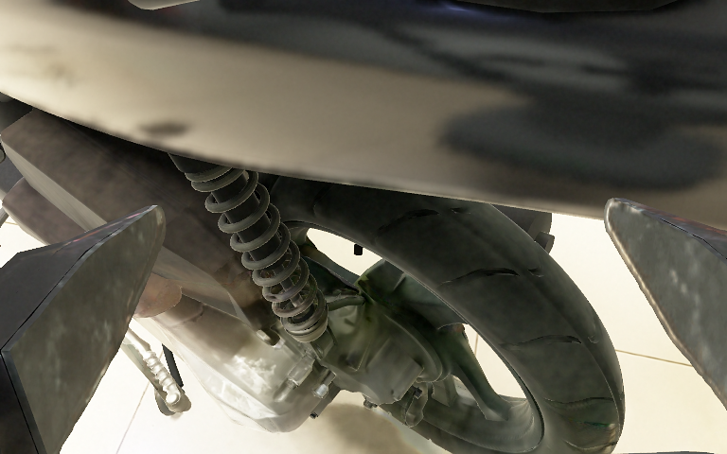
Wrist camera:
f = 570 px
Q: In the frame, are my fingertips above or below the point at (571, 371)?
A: In the frame, the fingertips are above the point at (571, 371).
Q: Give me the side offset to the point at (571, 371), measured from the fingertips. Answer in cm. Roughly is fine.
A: Probably 16 cm to the right.
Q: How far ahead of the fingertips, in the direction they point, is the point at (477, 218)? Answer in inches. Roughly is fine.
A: Looks like 11 in.
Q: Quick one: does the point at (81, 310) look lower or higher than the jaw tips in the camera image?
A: The point at (81, 310) is lower in the camera image.
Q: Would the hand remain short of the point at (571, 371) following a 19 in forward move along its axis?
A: No
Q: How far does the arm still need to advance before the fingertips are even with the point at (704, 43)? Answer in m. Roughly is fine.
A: 0.04 m forward.
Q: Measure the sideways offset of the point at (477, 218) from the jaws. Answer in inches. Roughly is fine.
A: Approximately 4 in to the right.
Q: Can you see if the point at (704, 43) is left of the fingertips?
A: No
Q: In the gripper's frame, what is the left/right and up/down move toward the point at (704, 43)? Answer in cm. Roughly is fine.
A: It's 9 cm to the right and 3 cm up.
